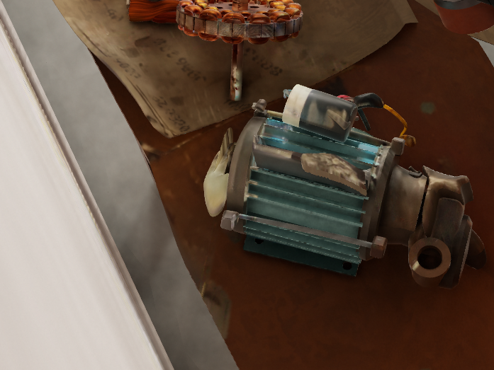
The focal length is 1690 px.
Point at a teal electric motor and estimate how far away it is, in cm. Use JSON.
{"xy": [366, 196], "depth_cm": 159.8}
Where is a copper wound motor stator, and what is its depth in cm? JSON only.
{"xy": [238, 4], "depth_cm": 174.3}
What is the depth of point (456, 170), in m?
1.75
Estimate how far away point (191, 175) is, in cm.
176.7
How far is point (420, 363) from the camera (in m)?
1.68
